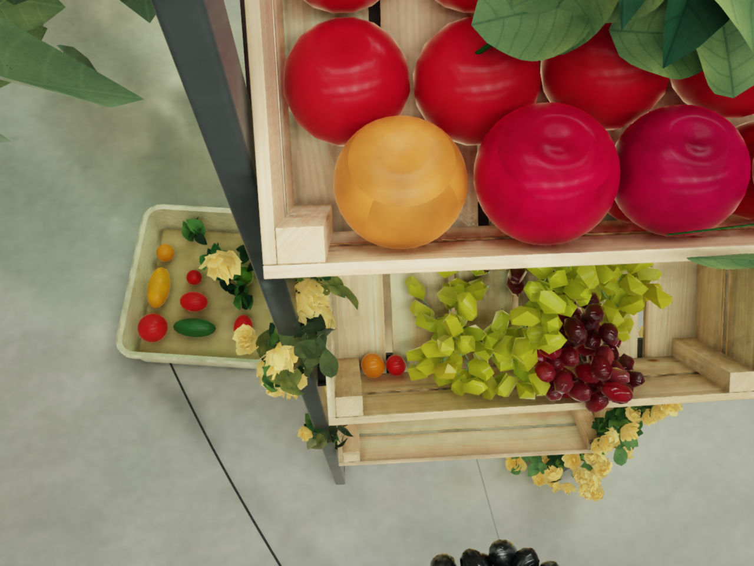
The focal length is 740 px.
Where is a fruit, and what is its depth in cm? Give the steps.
Position in the image: (405, 168)
Opposite edges: (333, 182), (467, 182)
Size in the image = 467 − 333 = 134 px
Real size ≈ 7.7 cm
Distance from the camera = focal length × real size ÷ size in the image = 740 × 7.7 ÷ 134 = 42.5 cm
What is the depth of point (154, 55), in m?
2.01
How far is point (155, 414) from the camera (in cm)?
161.9
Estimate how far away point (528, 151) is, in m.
0.40
